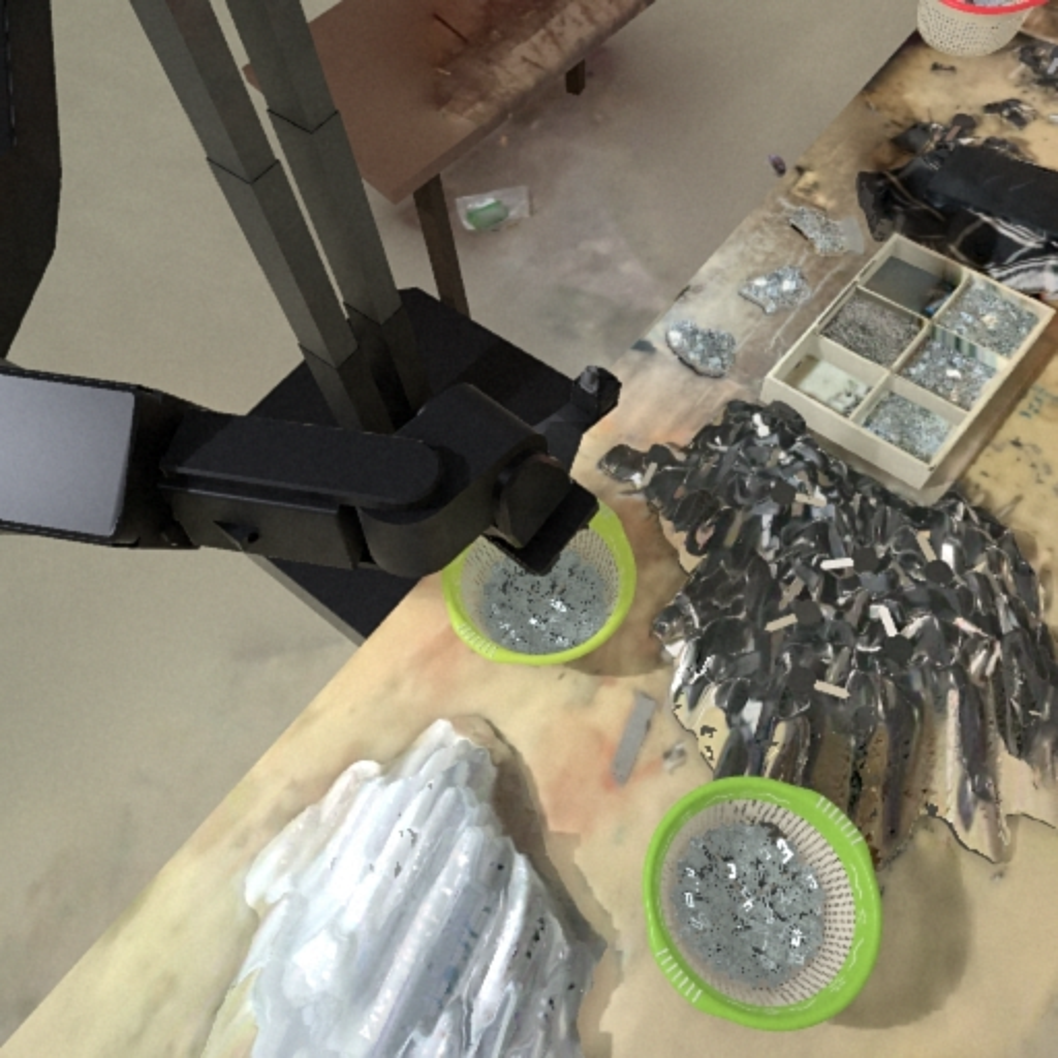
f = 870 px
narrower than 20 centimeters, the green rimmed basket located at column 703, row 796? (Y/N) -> Y
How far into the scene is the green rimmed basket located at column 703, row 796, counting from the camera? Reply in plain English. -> The range from the camera to the green rimmed basket located at column 703, row 796 is 61.6 centimeters.
